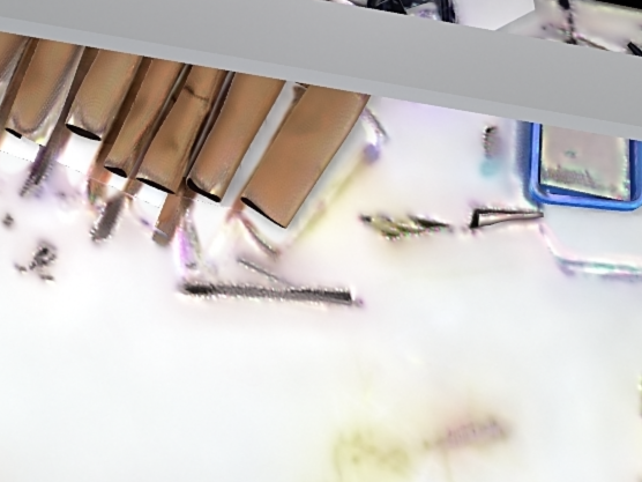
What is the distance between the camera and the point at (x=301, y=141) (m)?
2.17 m
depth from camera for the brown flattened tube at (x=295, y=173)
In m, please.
2.16 m
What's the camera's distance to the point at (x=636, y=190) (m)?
2.20 m
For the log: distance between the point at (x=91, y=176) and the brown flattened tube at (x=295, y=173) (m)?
0.36 m
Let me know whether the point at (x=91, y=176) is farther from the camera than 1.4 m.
yes
